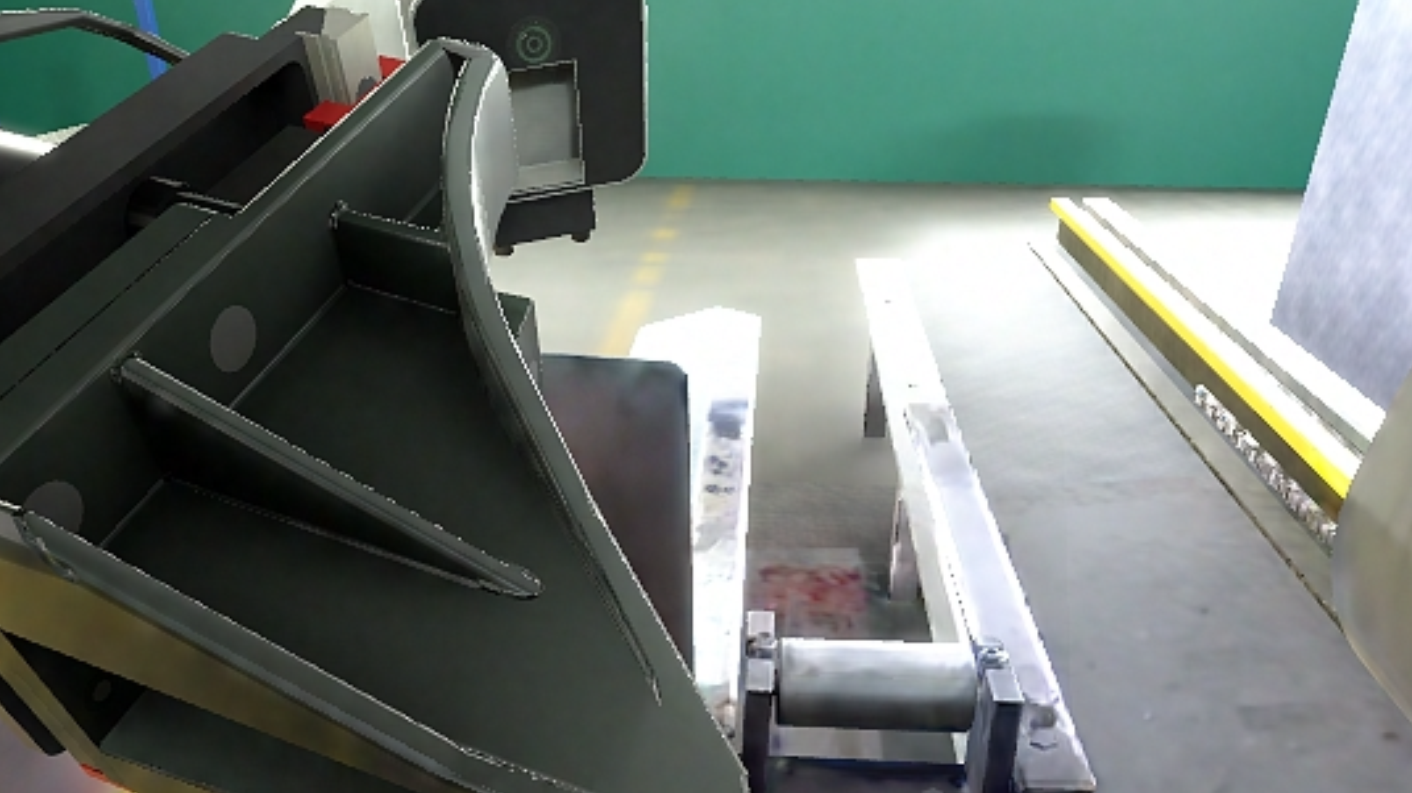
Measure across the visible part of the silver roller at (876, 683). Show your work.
True size ≈ 5.0 cm
Endpoints: (875, 729), (878, 643)
Size in pixels = √((878 - 875)² + (729 - 643)²) = 86 px
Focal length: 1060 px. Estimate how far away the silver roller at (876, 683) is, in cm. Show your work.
Distance from the camera = focal length · true size / size in pixels = 1060 · 5.0 / 86 = 61.6 cm
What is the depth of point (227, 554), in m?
0.12
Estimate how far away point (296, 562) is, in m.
0.12
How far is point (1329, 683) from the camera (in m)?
1.11
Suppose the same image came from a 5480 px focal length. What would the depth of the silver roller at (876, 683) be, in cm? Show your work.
Distance from the camera = focal length · true size / size in pixels = 5480 · 5.0 / 86 = 318.6 cm
